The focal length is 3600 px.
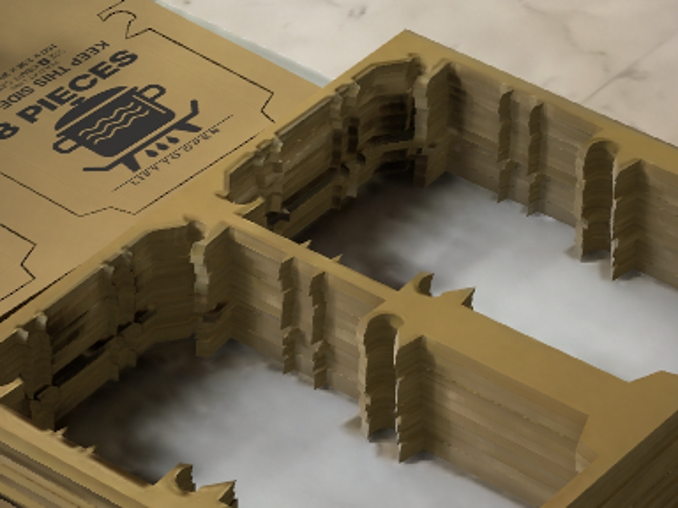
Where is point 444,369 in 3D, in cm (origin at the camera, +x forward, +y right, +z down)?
(235.1, 6.9, 7.6)

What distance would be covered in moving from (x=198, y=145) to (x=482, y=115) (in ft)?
0.691

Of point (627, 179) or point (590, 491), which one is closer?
point (590, 491)

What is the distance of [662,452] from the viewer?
7.508ft

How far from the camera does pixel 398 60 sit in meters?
2.596

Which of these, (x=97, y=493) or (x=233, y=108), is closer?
(x=97, y=493)

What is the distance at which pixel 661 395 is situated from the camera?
2.292 m

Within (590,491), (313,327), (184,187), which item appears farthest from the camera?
(184,187)

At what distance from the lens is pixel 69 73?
271.2 centimetres

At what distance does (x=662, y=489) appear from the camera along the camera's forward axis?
91.10 inches

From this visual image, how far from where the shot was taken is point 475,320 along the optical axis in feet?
7.735

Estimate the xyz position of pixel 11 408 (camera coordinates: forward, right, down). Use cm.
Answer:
(232.5, -21.1, 10.0)

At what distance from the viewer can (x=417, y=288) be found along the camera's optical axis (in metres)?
2.385

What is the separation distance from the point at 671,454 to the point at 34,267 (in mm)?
494

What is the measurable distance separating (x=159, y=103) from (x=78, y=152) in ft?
0.273

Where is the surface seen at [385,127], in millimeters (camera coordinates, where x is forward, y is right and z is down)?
(2624, 34, -92)

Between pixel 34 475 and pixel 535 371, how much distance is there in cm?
32.8

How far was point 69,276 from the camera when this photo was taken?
2404 millimetres

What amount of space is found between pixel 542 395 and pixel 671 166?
261mm

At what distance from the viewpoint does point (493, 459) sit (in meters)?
2.366

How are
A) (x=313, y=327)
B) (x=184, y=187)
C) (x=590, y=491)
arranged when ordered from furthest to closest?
(x=184, y=187) > (x=313, y=327) > (x=590, y=491)

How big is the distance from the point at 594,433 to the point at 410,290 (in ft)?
0.613

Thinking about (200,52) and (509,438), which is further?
(200,52)
